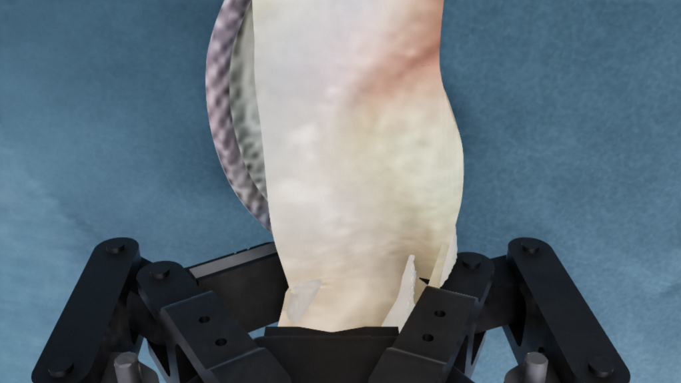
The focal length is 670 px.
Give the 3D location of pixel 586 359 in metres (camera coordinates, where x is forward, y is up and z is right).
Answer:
(0.143, -0.036, 0.053)

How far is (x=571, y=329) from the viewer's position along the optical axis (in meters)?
0.152

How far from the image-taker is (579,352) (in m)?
0.145

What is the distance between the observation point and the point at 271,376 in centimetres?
12.8

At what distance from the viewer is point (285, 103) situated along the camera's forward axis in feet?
0.453

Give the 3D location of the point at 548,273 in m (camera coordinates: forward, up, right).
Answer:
(0.172, -0.021, 0.053)

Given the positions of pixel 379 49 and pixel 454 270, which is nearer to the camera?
pixel 379 49

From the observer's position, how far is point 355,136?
0.470 ft

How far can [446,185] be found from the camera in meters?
0.147

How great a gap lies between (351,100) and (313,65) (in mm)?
12

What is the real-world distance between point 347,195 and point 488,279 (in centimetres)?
4.6

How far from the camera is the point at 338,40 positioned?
0.422 feet

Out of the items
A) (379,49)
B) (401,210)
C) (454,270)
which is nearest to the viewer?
(379,49)

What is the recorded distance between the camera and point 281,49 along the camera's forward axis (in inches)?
5.16

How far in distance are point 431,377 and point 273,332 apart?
42 mm

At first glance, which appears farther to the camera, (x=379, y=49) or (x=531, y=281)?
(x=531, y=281)

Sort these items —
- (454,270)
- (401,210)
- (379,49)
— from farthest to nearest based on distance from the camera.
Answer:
(454,270) → (401,210) → (379,49)

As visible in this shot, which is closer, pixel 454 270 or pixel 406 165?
pixel 406 165

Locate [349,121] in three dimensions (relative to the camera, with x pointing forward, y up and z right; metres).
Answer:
(0.142, 0.015, 0.002)

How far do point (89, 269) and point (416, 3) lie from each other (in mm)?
108

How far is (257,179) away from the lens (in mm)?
160

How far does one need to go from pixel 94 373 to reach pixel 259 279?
52mm
